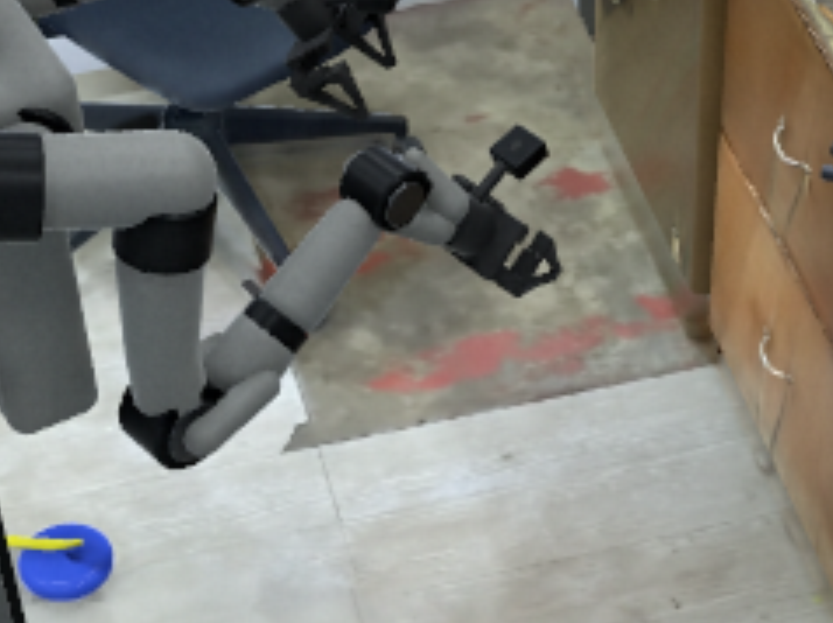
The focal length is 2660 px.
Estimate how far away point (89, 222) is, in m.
2.253
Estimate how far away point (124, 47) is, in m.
3.659
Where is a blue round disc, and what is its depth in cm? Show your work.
Position in the image: (64, 568)
Edge pixels: (21, 573), (111, 551)
Span in the image = √((111 - 21)² + (573 - 551)²) = 93 px
Physical span ≈ 12.5 cm
Distance = focal length · physical span / span in the image = 2660 · 12.5 / 93 = 357.5 cm
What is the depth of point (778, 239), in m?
3.402
